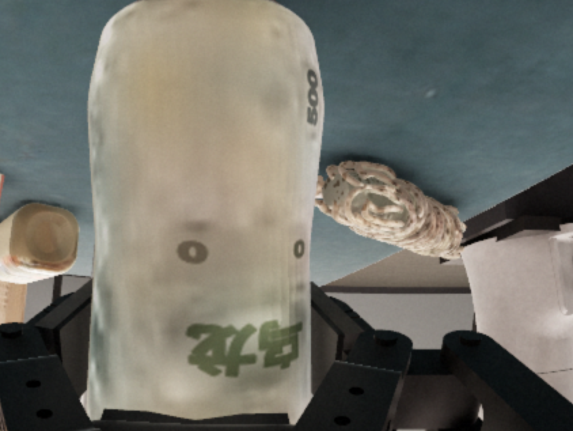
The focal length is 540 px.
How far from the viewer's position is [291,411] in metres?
0.117

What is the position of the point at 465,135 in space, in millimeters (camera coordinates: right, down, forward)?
(104, -44, 301)

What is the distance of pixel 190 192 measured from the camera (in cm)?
11.0

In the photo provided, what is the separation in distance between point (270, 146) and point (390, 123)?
0.183 metres

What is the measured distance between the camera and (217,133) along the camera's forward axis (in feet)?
0.364

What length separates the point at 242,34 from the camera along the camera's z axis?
11.4cm

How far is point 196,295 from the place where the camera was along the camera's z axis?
0.357 ft

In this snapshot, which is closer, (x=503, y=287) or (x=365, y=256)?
(x=503, y=287)

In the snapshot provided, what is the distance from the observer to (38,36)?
7.79 inches

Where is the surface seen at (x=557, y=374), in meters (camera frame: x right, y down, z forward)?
(0.272, 0.161, 0.483)

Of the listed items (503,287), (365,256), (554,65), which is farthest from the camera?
(365,256)

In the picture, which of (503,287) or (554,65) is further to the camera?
(503,287)

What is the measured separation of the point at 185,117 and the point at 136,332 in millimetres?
46

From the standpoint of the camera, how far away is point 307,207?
0.128 m

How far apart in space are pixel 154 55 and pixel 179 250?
43 millimetres

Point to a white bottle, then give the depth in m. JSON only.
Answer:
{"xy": [174, 317], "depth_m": 0.108}

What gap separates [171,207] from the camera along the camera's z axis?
0.110m

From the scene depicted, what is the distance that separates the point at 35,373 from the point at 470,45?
202 millimetres
